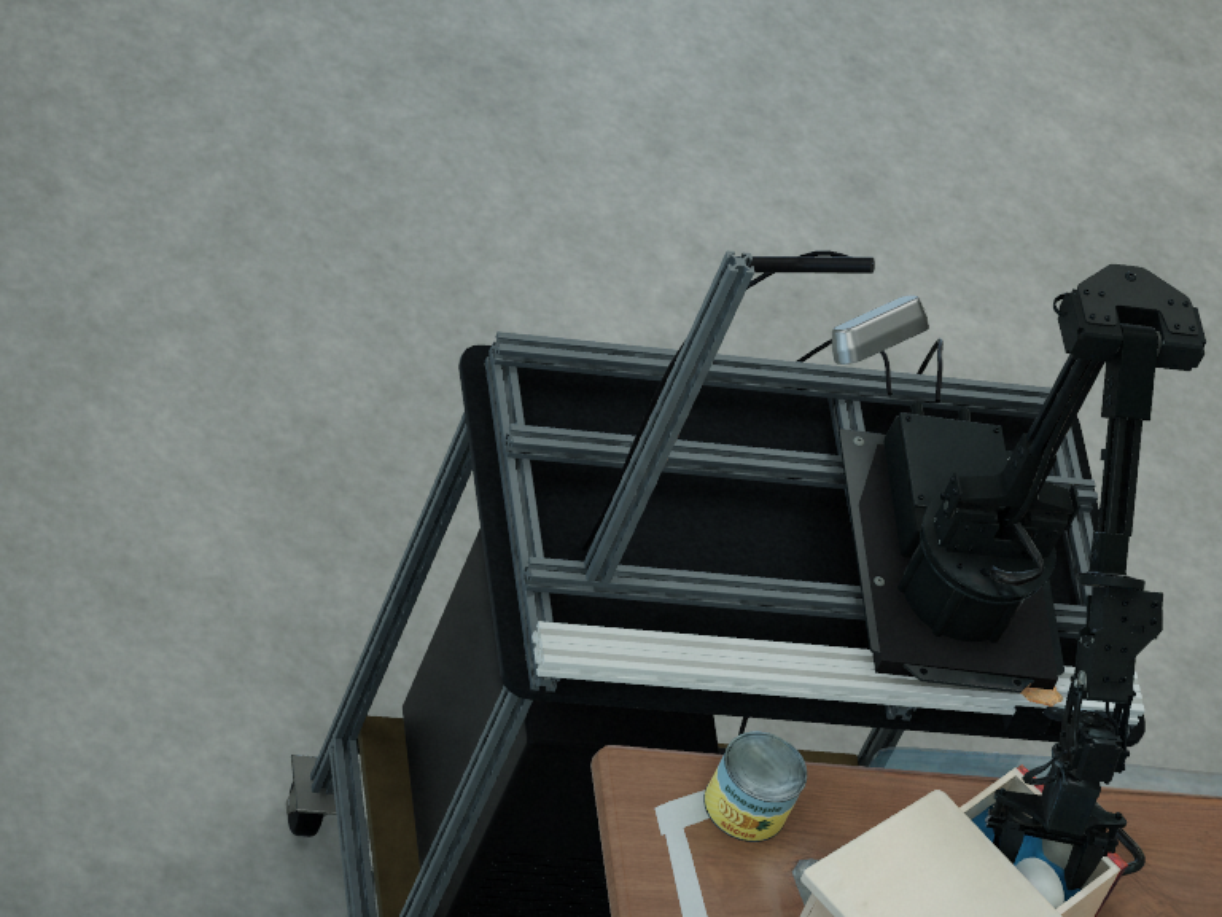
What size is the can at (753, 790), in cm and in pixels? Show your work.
Physical size ≈ 8.2 cm
Opposite edges: (730, 835), (781, 737)
Size in the image = √((781 - 730)² + (835 - 737)²) = 110 px
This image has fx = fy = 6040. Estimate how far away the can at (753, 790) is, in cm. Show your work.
Distance from the camera = focal length · physical size / size in the image = 6040 · 8.2 / 110 = 450.3 cm
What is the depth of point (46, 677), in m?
5.237
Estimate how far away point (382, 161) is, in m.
5.760
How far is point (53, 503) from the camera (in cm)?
536.3
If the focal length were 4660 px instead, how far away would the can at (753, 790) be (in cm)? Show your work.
Distance from the camera = focal length · physical size / size in the image = 4660 · 8.2 / 110 = 347.4 cm
